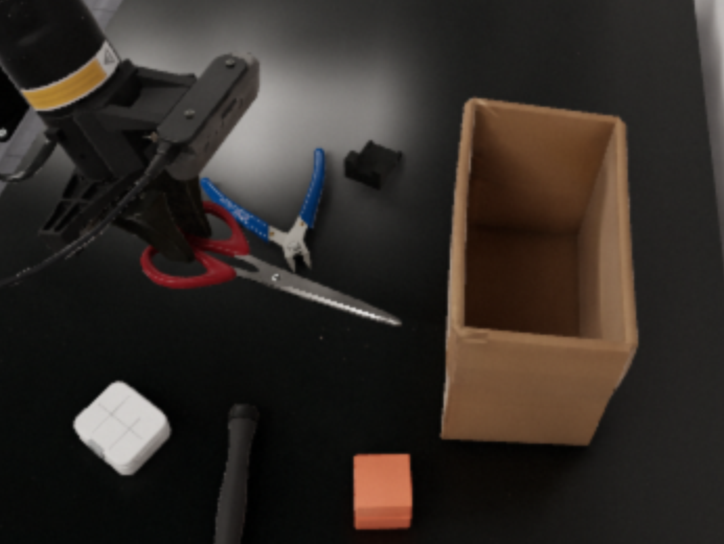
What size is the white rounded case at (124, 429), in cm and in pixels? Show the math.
True size ≈ 5.5 cm
Endpoints: (95, 399), (151, 456)
Apparent size = √((151 - 95)² + (456 - 399)²) = 80 px
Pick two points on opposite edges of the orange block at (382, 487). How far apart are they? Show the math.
True size ≈ 4.6 cm
Endpoints: (382, 454), (382, 528)
Apparent size = 528 - 454 = 74 px
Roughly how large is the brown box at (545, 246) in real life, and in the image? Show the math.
True size ≈ 22.9 cm
Endpoints: (536, 443), (553, 108)
Apparent size = √((553 - 536)² + (443 - 108)²) = 335 px
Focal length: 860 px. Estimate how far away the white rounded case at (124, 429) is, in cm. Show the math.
Distance = focal length × true size / apparent size = 860 × 5.5 / 80 = 59.1 cm
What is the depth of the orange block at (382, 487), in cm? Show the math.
Distance = focal length × true size / apparent size = 860 × 4.6 / 74 = 53.5 cm
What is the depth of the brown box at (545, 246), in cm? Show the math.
Distance = focal length × true size / apparent size = 860 × 22.9 / 335 = 58.8 cm
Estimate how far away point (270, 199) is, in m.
0.729
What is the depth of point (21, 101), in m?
0.774
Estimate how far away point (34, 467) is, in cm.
57.1
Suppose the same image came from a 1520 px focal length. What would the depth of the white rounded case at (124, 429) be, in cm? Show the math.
Distance = focal length × true size / apparent size = 1520 × 5.5 / 80 = 104.5 cm
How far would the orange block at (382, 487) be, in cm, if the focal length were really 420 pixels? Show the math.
Distance = focal length × true size / apparent size = 420 × 4.6 / 74 = 26.1 cm
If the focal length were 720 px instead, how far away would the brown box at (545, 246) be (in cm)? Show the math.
Distance = focal length × true size / apparent size = 720 × 22.9 / 335 = 49.2 cm
